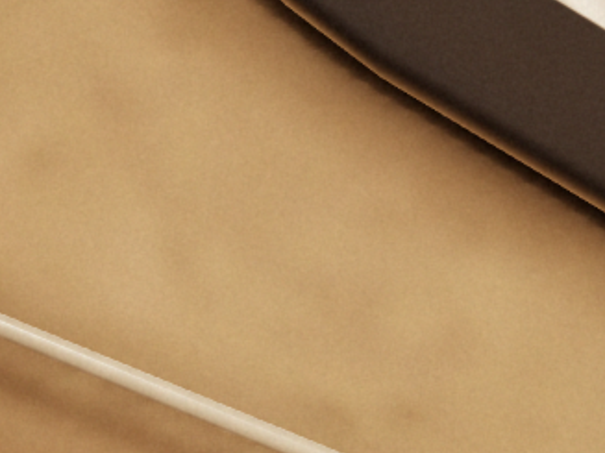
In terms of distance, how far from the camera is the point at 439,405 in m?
0.26

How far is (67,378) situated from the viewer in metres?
0.27

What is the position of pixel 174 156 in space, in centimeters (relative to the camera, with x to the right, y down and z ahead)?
(-1.9, -1.1, 27.7)

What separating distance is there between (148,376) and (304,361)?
2.3cm

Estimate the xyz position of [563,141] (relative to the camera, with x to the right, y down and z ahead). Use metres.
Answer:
(0.035, -0.012, 0.252)

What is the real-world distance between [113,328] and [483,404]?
5.5 centimetres

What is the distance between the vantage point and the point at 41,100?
284mm

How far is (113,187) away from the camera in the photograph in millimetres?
277

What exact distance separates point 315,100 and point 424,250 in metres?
0.03

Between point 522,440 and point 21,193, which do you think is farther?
point 21,193

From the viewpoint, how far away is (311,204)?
0.27 metres

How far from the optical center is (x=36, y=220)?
278mm

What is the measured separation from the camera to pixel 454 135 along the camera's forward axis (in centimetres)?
27.1

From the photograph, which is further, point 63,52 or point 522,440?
point 63,52

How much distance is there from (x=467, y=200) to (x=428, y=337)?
0.02 meters

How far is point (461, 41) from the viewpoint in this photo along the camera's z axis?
0.26m

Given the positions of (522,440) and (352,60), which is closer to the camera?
(522,440)

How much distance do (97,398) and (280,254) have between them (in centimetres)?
3.4

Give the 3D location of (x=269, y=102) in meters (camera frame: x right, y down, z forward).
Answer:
(-0.005, -0.019, 0.277)

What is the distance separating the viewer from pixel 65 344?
260mm
